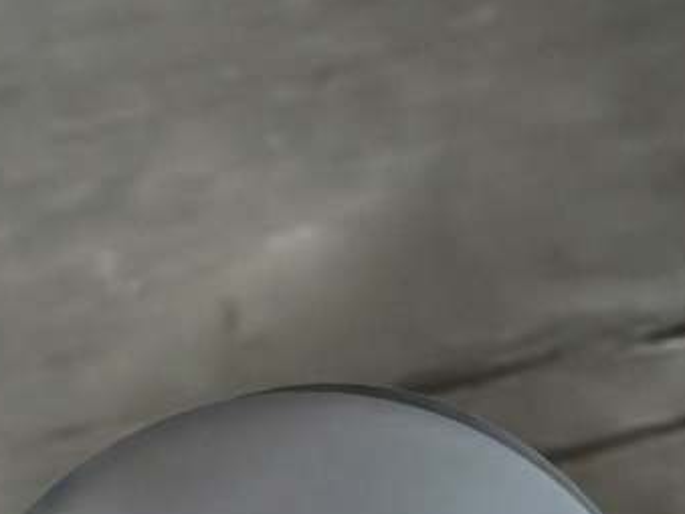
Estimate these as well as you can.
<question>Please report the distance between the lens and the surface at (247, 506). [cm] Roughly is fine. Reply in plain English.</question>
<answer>The surface at (247, 506) is at a depth of 11 cm.</answer>
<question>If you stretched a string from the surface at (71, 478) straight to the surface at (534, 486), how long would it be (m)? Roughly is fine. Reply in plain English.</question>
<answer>The surface at (534, 486) lies at a distance from the surface at (71, 478) of about 0.04 m.</answer>
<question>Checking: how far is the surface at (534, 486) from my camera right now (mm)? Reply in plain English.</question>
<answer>The distance from the camera to the surface at (534, 486) is 115 mm.</answer>
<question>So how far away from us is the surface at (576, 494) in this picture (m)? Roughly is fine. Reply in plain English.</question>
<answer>Looking through the camera, the surface at (576, 494) is about 0.12 m away.</answer>
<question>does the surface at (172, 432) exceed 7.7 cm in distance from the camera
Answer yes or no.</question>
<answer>Yes.</answer>
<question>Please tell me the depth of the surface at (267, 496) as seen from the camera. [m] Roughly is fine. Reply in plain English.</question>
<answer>The estimated depth of the surface at (267, 496) from the camera is 0.11 m.</answer>
